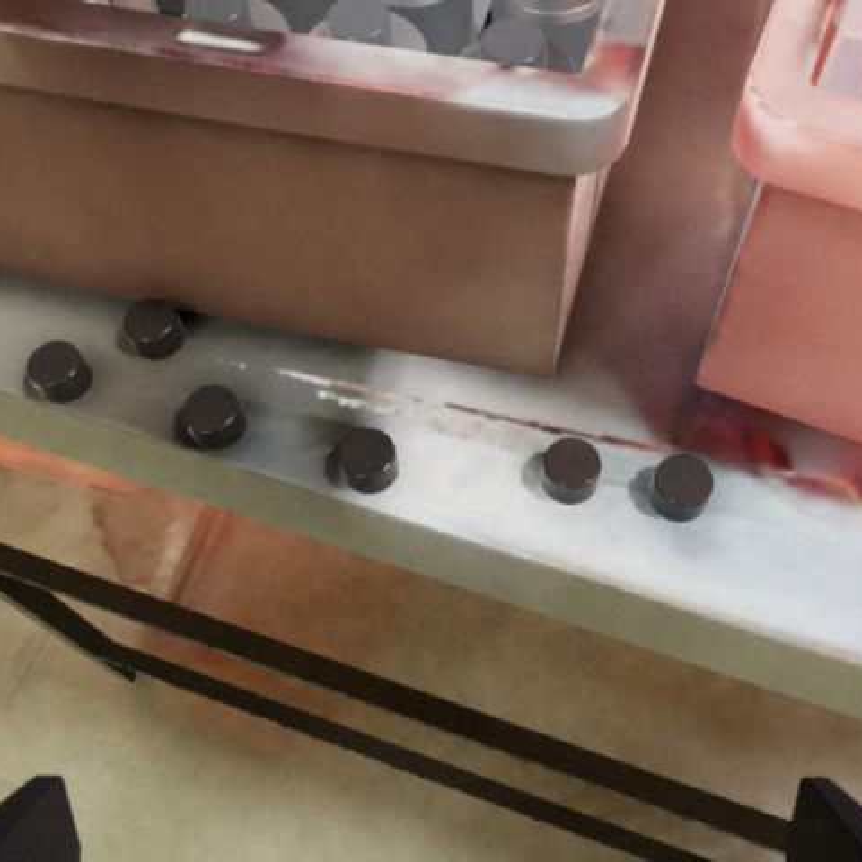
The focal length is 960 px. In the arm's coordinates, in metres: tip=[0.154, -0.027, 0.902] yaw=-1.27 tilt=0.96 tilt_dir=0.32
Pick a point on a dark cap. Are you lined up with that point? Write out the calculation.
Dark cap: pixel (568, 464)
Where the gripper would land, going straight down: below the picture
Offset right in the picture ≈ 0.031 m
Offset up in the picture ≈ 0.107 m
Picture right, in the arm's axes = (cos(yaw), sin(yaw)) = (cos(-1.27), sin(-1.27)) = (0.296, -0.955)
Picture up, in the arm's axes = (-sin(yaw), cos(yaw)) = (0.955, 0.296)
Move = offset right * picture right + offset up * picture up = 0.031 * (0.296, -0.955) + 0.107 * (0.955, 0.296) = (0.111, 0.002) m
Goal = tip + move = (0.154, -0.027) + (0.111, 0.002) = (0.265, -0.025) m
Length of the move = sqrt(0.111^2 + 0.002^2) = 0.111 m
Lined up (within 0.02 m)? 0.111 >= 0.02, so no
